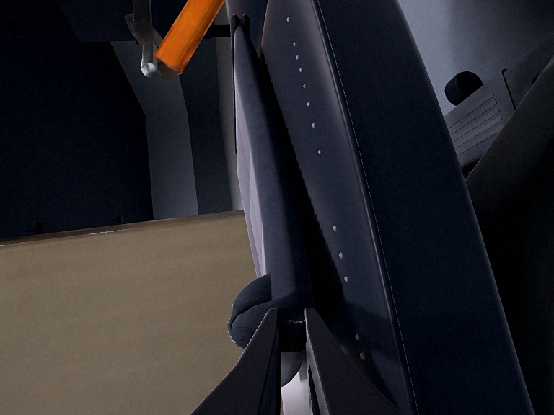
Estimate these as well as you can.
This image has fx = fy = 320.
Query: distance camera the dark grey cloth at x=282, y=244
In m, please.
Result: 0.115 m
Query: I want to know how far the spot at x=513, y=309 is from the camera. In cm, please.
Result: 17.4 cm
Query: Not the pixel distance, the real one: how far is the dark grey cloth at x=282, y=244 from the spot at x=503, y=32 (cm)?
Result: 61.9 cm
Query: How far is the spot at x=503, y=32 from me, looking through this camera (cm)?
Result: 51.8 cm
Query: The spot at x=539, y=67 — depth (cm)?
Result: 40.6 cm
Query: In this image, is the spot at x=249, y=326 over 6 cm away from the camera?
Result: Yes
